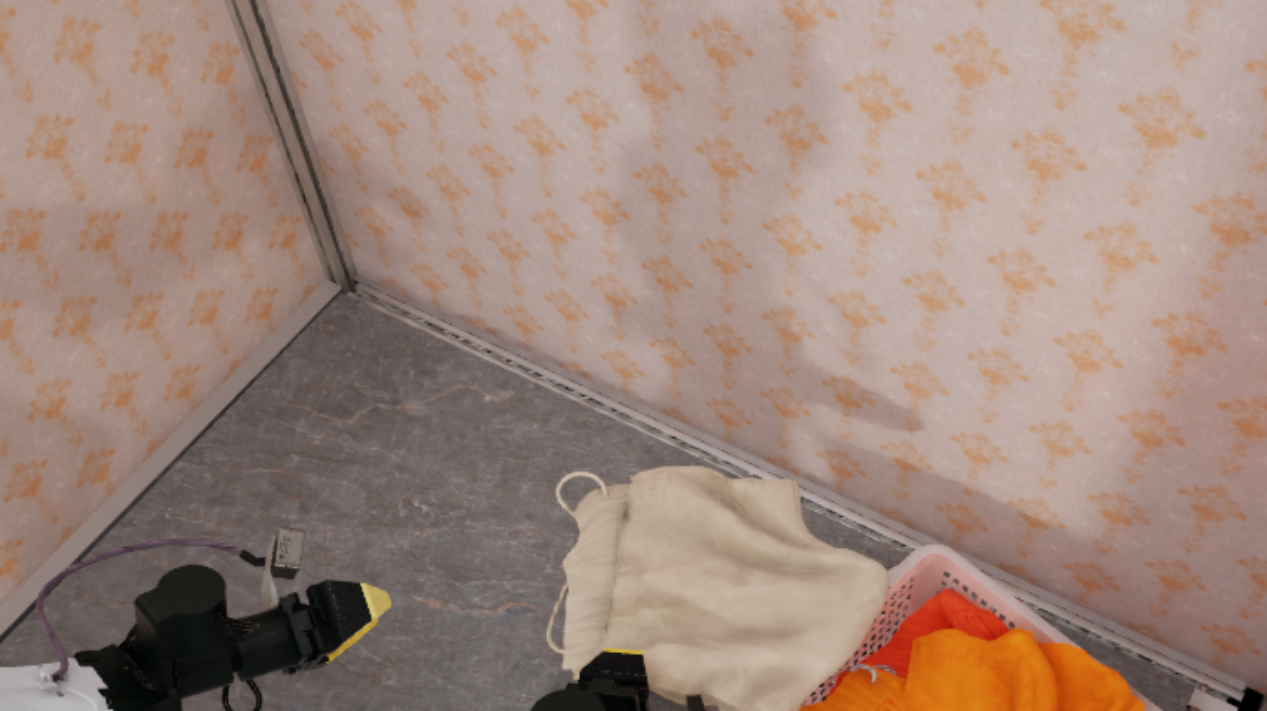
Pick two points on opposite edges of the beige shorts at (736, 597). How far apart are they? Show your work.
True size ≈ 28.8 cm
Edges: (573, 548), (866, 636)
Size in the image = √((866 − 573)² + (636 − 548)²) = 306 px
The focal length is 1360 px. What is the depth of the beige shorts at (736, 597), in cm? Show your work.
Distance from the camera = focal length × true size / size in the image = 1360 × 28.8 / 306 = 128.0 cm
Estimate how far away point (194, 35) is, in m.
1.414
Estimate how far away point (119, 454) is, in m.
1.579
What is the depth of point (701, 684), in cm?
118.5
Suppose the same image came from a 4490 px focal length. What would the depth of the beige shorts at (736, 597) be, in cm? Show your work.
Distance from the camera = focal length × true size / size in the image = 4490 × 28.8 / 306 = 422.6 cm
